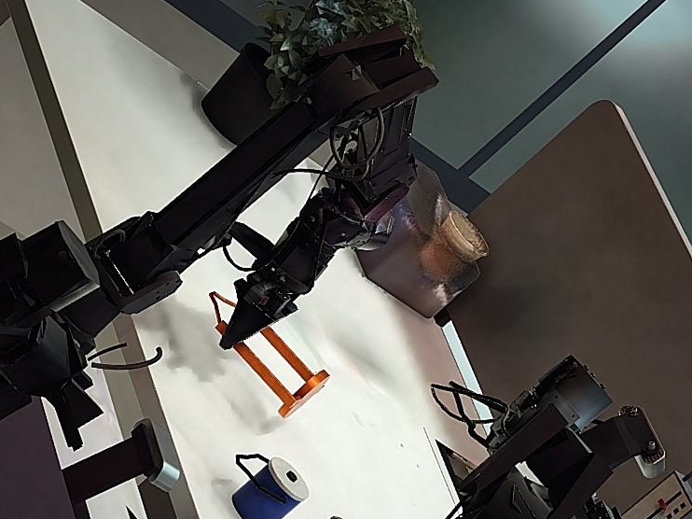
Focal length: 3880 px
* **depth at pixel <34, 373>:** 3.06 m
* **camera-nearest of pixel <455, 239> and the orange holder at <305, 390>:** The orange holder at <305, 390>
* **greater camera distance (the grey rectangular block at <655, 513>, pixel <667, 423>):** Pixel <667, 423>
